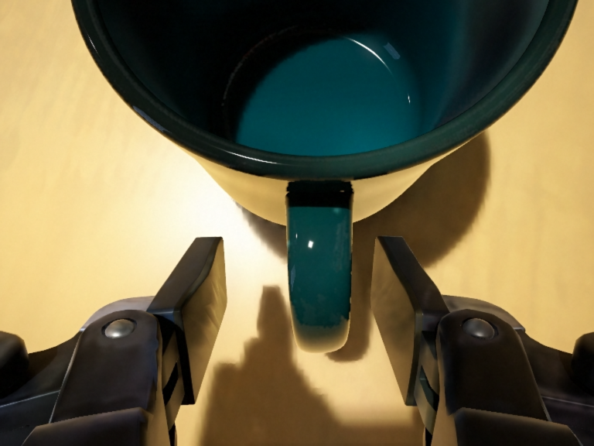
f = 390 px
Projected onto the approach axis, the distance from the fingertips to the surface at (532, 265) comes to 4 centimeters.
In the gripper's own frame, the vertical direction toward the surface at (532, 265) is down.
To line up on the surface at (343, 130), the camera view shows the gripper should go up.
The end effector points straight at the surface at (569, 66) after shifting 12 centimeters right and 5 centimeters up.
